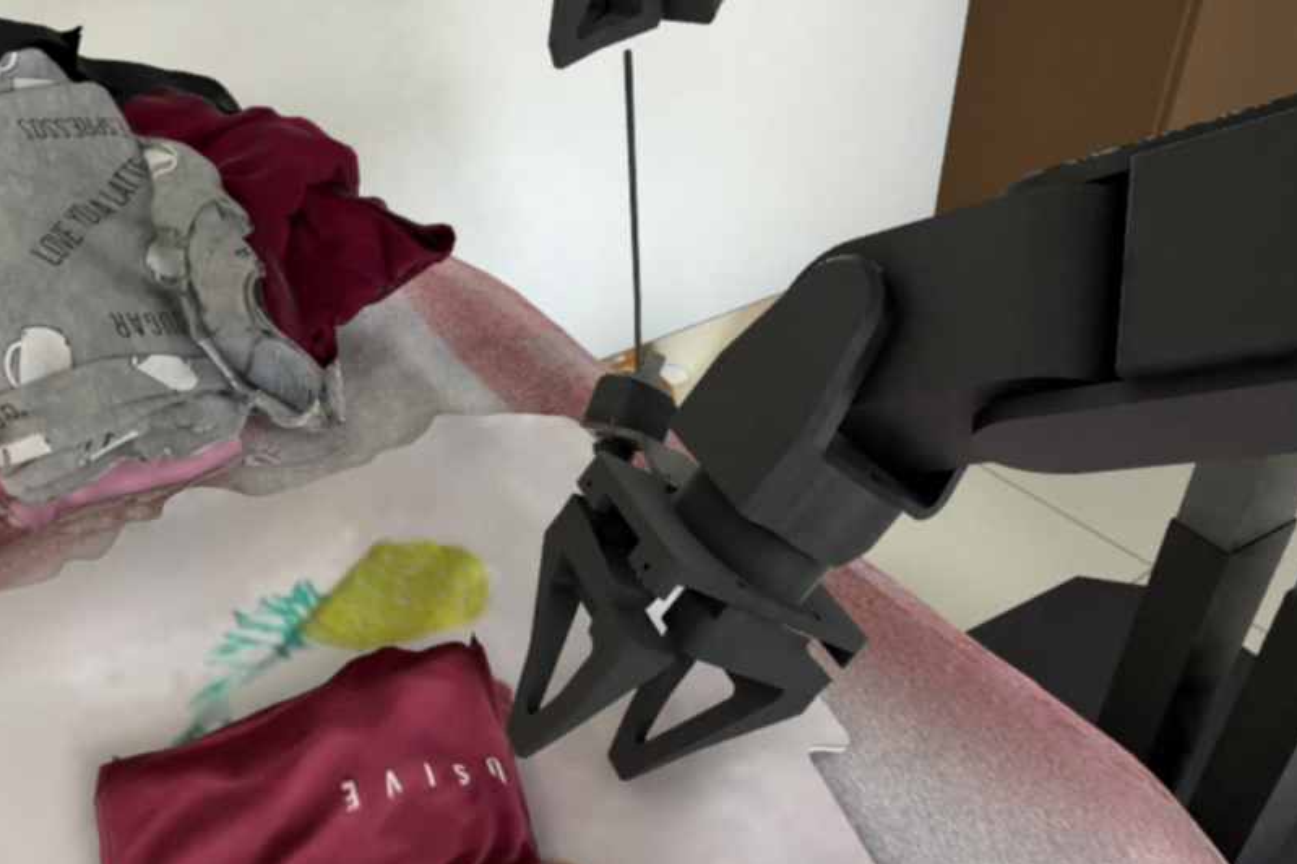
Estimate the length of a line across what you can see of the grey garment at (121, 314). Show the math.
True size: about 22.8 cm
Edge pixels: (5, 52), (186, 459)
Size in the image = sqrt((186 - 5)^2 + (459 - 52)^2) = 445 px
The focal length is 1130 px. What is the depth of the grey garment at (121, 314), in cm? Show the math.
Depth = focal length * true size / size in the image = 1130 * 22.8 / 445 = 57.9 cm
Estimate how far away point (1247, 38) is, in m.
1.87
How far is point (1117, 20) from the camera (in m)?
1.85
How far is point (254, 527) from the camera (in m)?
0.58
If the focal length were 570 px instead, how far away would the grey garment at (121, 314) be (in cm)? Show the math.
Depth = focal length * true size / size in the image = 570 * 22.8 / 445 = 29.2 cm
